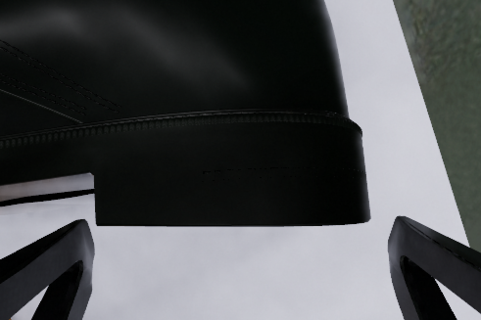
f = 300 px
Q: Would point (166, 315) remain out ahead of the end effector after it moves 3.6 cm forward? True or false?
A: true
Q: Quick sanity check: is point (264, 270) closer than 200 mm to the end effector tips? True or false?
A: true
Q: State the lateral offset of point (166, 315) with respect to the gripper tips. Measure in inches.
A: left by 2.0 in
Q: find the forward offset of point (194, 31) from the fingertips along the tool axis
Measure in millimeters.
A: 14 mm
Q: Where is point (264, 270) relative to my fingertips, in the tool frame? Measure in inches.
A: right by 0.6 in, then down by 3.7 in, then forward by 2.6 in
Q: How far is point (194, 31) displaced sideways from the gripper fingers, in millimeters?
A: left by 12 mm
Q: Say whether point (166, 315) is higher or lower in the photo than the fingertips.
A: lower
